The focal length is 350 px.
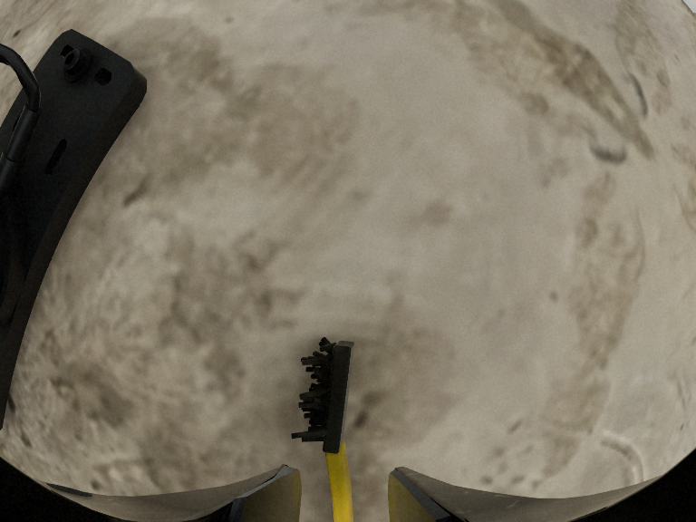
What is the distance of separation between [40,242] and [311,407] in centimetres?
11.5

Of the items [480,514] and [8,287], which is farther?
[8,287]

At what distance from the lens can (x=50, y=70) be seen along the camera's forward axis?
9.4 centimetres

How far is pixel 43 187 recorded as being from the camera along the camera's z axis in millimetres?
93

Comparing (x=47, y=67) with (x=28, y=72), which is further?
(x=47, y=67)

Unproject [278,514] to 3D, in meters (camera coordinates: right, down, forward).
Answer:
(-0.015, 0.054, 0.060)

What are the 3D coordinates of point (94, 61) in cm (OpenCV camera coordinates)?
(-9.9, -7.8, 9.4)

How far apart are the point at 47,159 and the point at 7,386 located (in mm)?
110

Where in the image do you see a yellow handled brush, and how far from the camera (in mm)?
(332, 382), 95 mm

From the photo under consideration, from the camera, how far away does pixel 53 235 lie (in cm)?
9.8

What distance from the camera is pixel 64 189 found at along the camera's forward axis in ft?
0.306

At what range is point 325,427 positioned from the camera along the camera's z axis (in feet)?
0.309

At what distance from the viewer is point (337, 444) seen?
9.3cm

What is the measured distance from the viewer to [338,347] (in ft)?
0.312

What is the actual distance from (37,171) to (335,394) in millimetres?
138

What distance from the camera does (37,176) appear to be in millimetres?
93

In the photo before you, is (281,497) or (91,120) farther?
(91,120)
